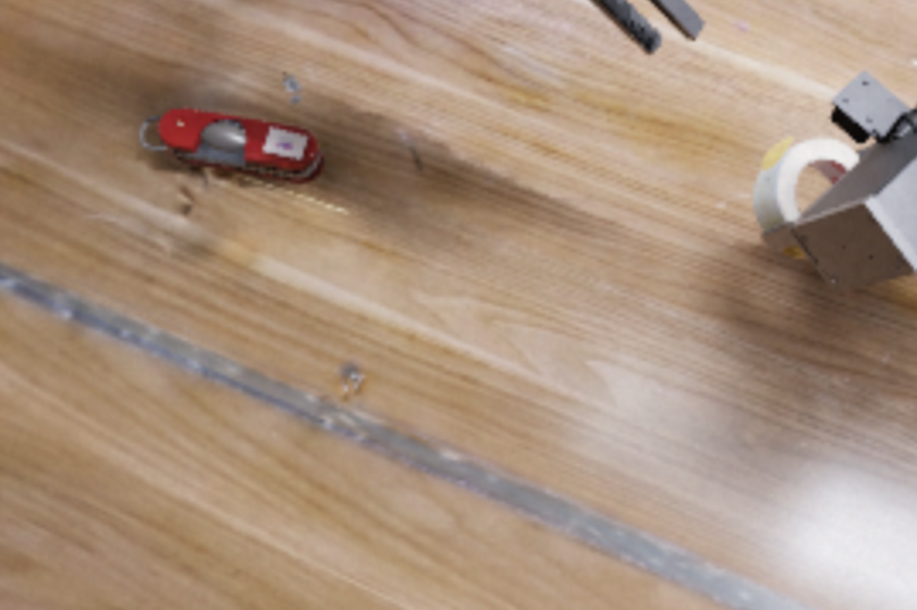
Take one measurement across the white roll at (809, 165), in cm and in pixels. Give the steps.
Actual size: about 6.4 cm
Edge pixels: (757, 214), (838, 139)
Apparent size = sqrt((838 - 757)^2 + (214 - 139)^2) = 110 px
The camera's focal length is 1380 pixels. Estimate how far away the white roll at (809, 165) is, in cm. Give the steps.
Distance = focal length * actual size / apparent size = 1380 * 6.4 / 110 = 80.3 cm
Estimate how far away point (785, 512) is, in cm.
87.4
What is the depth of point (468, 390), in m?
0.918
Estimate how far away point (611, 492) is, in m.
0.887
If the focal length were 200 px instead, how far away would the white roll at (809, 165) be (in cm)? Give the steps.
Distance = focal length * actual size / apparent size = 200 * 6.4 / 110 = 11.6 cm
